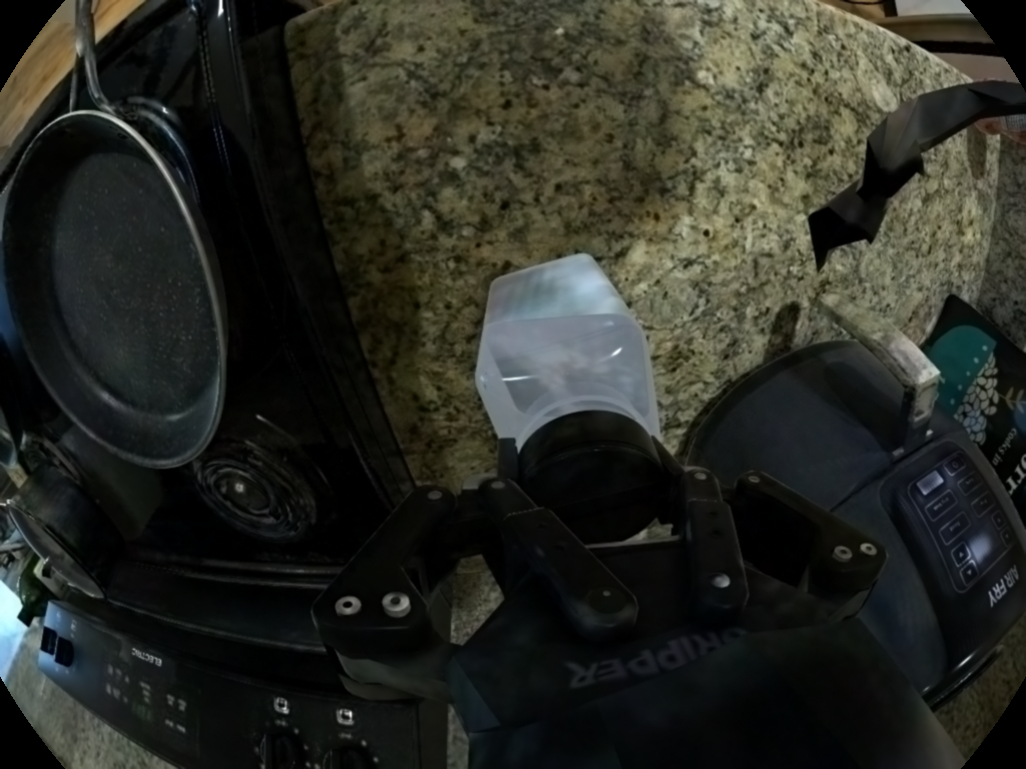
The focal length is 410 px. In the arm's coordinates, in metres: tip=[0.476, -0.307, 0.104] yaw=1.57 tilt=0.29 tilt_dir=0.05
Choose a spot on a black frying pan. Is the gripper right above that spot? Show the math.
Black frying pan: pixel (134, 332)
Where the gripper would land: (558, 382)
Gap right in the picture ≈ -0.314 m
Gap up in the picture ≈ 0.031 m
Picture right, in the arm's axes = (cos(yaw), sin(yaw)) = (cos(1.57), sin(1.57)) = (0.001, 1.000)
Picture up, in the arm's axes = (-sin(yaw), cos(yaw)) = (-1.000, 0.001)
Move = gap right · picture right + gap up · picture up = -0.314 · (0.001, 1.000) + 0.031 · (-1.000, 0.001) = (-0.031, -0.314) m
Target = tip + move = (0.476, -0.307) + (-0.031, -0.314) = (0.445, -0.621) m
Distance to move = √((-0.031)² + (-0.314)²) = 0.316 m
Lined up (within 0.02 m)? 0.316 ≥ 0.02, so no
